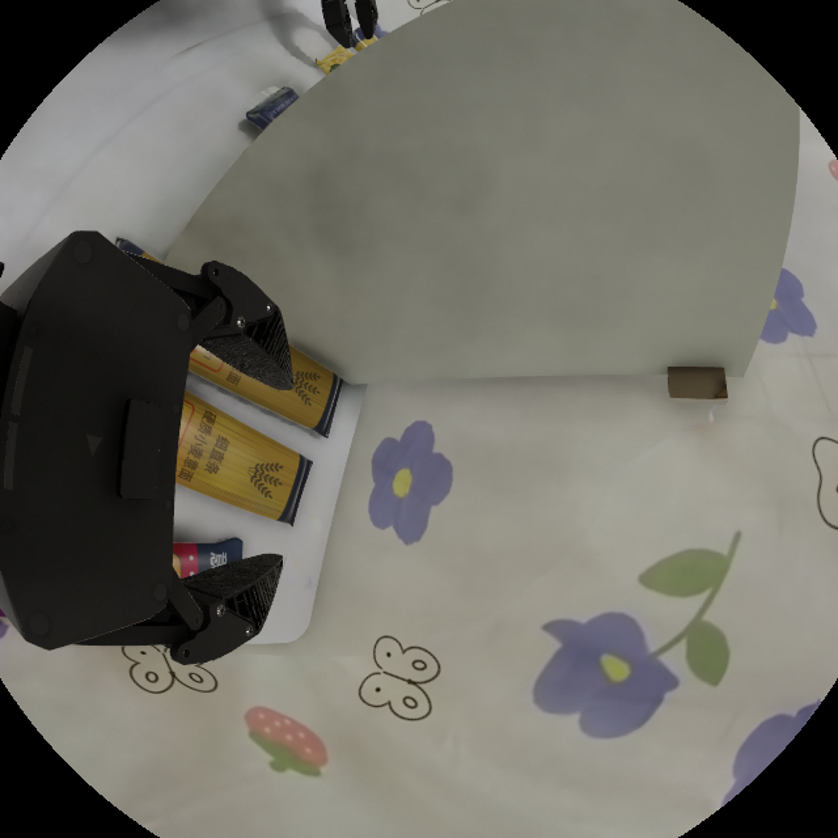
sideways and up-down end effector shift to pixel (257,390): Left by 2.9 inches, up by 2.9 inches.
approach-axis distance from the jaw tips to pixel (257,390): 2.7 inches.
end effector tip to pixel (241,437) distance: 4.2 inches.
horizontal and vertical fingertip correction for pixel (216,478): Left by 3.8 inches, down by 0.3 inches.
